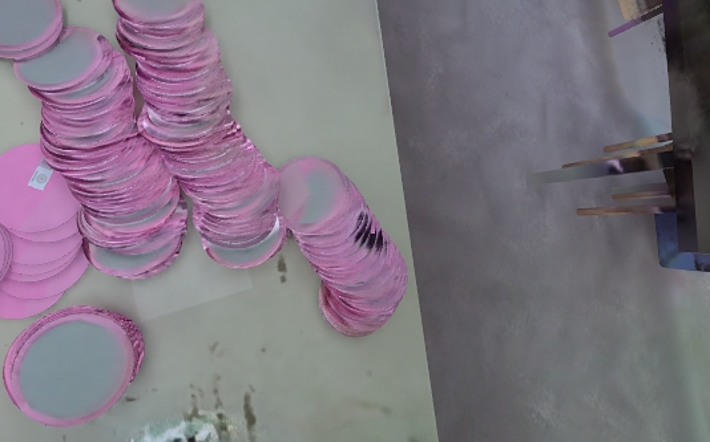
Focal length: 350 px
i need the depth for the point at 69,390 Approx. 51.8 centimetres
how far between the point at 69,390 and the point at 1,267 Approx. 25.1 centimetres
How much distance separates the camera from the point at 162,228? Approx. 60.5 centimetres
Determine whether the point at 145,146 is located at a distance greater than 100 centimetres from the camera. No
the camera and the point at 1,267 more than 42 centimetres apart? Yes
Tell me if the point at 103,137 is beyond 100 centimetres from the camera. No
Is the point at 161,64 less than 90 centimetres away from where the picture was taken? Yes
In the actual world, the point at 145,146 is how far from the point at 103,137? Approx. 7.0 centimetres
